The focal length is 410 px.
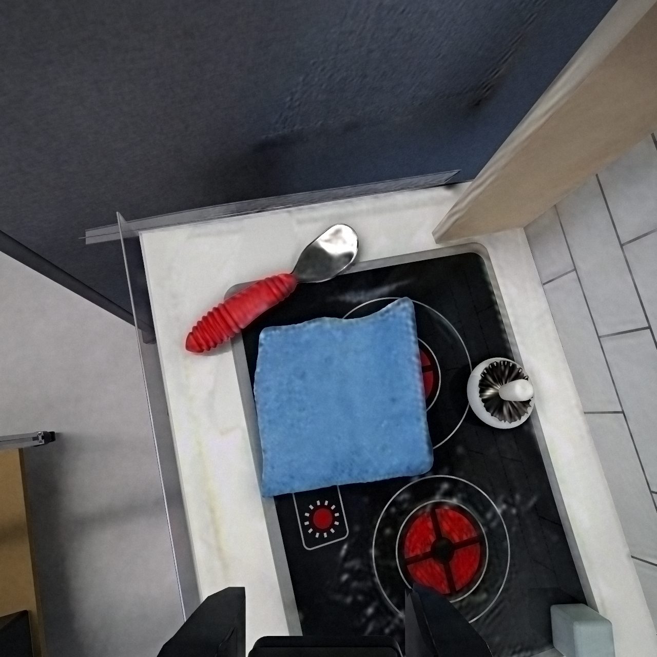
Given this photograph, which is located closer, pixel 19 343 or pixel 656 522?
pixel 656 522

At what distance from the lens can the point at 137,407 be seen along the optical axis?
0.754 metres

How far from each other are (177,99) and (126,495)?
26.68 inches

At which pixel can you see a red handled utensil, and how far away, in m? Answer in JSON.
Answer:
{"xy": [337, 240], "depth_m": 0.289}

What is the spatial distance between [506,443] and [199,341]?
0.708ft

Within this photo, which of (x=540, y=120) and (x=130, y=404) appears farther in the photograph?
(x=130, y=404)

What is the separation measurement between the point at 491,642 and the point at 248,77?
16.55 inches

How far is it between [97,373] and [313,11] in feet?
2.300

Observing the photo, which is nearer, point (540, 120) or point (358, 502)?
point (540, 120)

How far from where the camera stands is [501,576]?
10.34 inches

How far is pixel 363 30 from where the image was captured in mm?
315

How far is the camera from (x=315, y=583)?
0.248 metres

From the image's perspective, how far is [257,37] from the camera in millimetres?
279

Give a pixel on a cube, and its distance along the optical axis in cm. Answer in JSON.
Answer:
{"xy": [573, 621], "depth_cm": 24.2}

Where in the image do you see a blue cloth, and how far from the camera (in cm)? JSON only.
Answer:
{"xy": [363, 397], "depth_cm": 26.6}

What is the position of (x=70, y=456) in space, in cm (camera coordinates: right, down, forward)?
(-45.8, 22.6, 72.5)

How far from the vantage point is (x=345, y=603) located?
0.248m

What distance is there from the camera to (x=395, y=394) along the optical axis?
0.883ft

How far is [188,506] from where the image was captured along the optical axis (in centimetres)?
25.1

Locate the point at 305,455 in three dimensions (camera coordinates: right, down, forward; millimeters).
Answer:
(-15, 79, 254)
